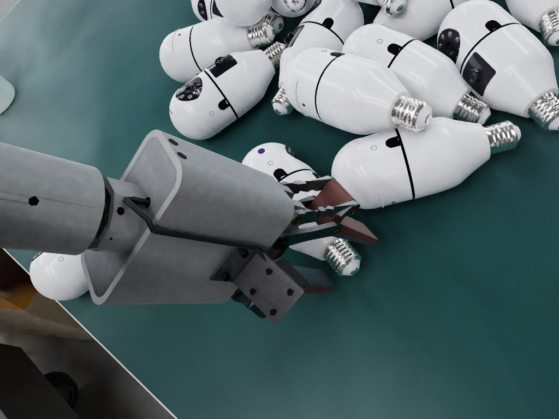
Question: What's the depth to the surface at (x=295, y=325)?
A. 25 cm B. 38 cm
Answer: B

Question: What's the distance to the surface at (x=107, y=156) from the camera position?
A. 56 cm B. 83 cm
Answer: A

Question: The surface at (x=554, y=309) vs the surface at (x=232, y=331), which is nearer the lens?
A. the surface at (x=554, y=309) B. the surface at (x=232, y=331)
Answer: A

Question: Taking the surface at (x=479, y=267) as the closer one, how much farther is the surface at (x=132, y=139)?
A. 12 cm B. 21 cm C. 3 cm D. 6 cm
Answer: B

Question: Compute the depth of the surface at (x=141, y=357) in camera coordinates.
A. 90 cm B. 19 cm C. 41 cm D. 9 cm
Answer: C

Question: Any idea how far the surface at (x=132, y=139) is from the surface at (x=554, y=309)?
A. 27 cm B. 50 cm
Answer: B

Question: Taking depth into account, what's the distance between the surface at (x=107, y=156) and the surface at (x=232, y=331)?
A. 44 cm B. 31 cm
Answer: B

